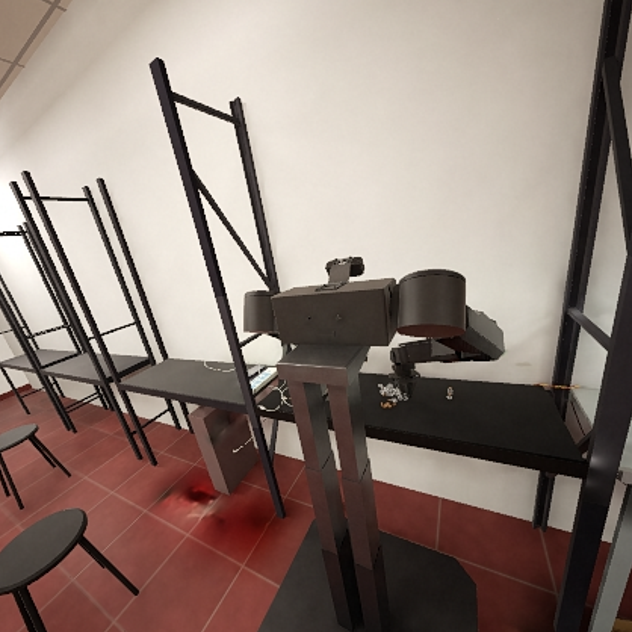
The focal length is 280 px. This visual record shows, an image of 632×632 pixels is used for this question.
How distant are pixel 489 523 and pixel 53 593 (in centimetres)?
213.2

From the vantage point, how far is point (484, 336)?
0.65 m

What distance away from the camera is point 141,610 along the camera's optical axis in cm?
104.5

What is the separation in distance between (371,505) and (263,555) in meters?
1.00

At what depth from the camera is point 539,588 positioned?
1.01 meters

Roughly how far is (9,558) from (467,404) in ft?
5.99

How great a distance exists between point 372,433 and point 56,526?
1365mm

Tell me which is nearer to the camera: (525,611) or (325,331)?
(325,331)

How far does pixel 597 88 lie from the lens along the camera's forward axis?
82.9 centimetres

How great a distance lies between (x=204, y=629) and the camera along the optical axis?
3.169 ft

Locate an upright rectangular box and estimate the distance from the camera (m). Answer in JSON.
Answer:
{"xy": [223, 469], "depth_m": 1.543}

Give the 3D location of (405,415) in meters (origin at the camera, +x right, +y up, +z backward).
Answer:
(0.325, -0.380, -1.015)

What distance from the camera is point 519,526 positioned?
1.24m

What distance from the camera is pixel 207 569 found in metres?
1.18

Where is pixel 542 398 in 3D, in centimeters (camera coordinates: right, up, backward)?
(78.7, -30.5, -100.7)

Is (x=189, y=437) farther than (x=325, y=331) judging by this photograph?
Yes

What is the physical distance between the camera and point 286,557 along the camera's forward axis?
120.3 centimetres

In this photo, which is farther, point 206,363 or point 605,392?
point 206,363
